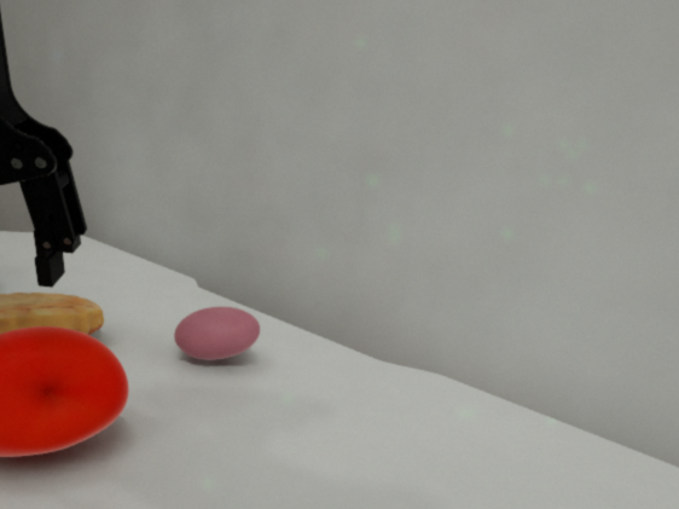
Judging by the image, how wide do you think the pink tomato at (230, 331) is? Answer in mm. 42 mm
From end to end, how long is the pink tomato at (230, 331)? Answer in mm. 67 mm
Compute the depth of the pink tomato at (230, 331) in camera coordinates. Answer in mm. 387 mm
